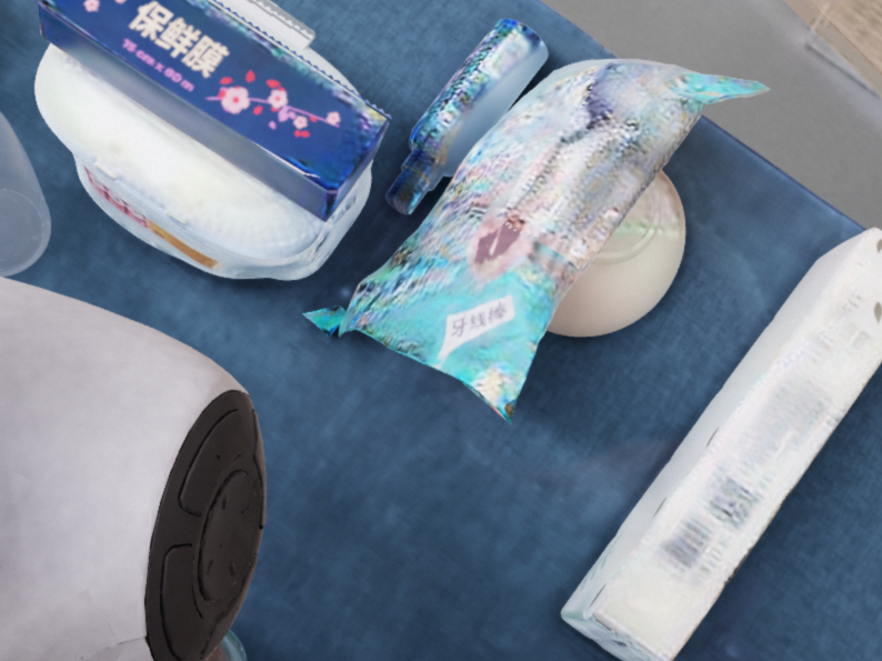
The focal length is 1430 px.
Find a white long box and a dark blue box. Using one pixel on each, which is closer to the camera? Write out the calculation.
White long box: pixel (797, 353), depth: about 76.2 cm
Dark blue box: pixel (198, 70), depth: about 64.9 cm
Comparison: 64.9 < 76.2
Closer to the camera: dark blue box
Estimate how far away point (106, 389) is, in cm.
32.2
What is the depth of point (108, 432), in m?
0.314
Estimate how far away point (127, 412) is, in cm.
31.8
